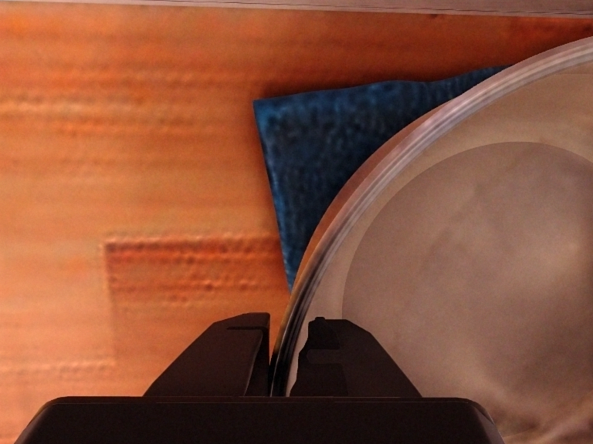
**Let me know the depth of the spot at pixel (217,128). Measure in centimetres.**
12.6 centimeters.

**What is the distance between the spot at pixel (398,153) and the spot at pixel (517,274), measured point to point? Measure in centimetres.**
7.3 centimeters.

**Which one's further back, the spot at pixel (277,256) or the spot at pixel (398,153)?**
The spot at pixel (277,256).

**distance from camera to the spot at pixel (312,116)? Measure in centimetres.**
12.1 centimeters.

**Compute the depth of the spot at pixel (121,261) in camera coordinates. Measure in centimetres.**
13.1 centimeters.

**distance from camera to the spot at pixel (480,287)? Measure in centimetres.**
13.6 centimeters.

**Judging from the image, how far is the spot at pixel (217,128) from the spot at pixel (277,256)? Measure in centimetres.**
3.3 centimeters.

**How far does the camera sit from the spot at pixel (517,274)? Measure in centimetres.**
13.6 centimeters.

